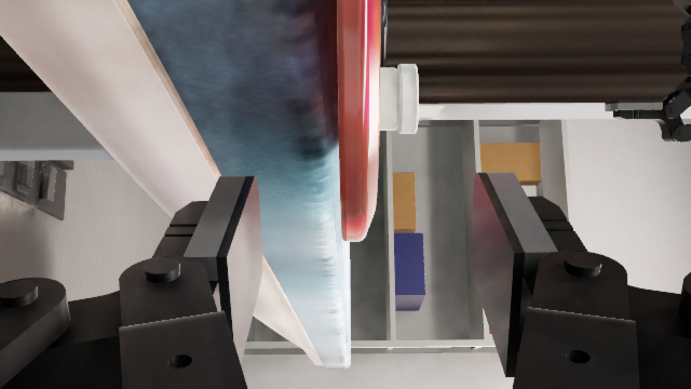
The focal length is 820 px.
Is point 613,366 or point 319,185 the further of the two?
point 319,185

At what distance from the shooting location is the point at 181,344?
0.089m

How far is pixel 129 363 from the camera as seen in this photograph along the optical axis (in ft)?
0.281

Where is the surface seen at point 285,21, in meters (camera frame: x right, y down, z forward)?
(-0.010, -0.029, 0.138)

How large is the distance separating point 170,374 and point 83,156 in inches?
40.71

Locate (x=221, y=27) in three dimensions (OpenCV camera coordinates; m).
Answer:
(-0.021, -0.029, 0.140)

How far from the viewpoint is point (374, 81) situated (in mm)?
133

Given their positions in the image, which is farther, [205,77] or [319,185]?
[319,185]

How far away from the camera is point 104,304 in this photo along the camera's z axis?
11.7cm

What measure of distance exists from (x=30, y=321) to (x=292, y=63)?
7.2 cm

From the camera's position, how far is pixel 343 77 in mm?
129

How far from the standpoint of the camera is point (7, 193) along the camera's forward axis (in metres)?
1.782

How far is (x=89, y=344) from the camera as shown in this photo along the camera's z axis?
0.356 feet

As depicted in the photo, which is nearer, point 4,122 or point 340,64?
point 340,64

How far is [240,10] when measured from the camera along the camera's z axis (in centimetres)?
13.4

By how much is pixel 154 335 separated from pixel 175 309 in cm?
1.5

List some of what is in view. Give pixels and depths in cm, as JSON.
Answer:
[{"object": "red round disc", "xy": [364, 139], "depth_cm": 13.5}]
